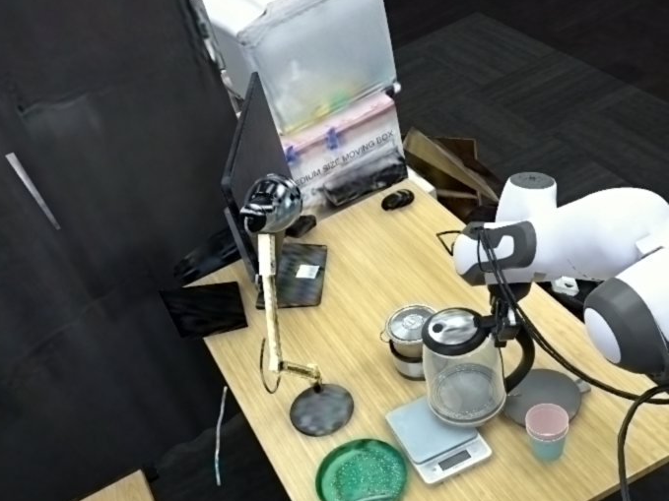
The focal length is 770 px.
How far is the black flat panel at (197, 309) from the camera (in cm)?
210.2
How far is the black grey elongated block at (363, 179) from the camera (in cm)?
229.2
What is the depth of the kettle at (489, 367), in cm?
154.0
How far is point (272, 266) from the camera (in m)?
1.462
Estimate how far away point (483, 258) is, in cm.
112.9
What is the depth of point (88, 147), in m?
1.947
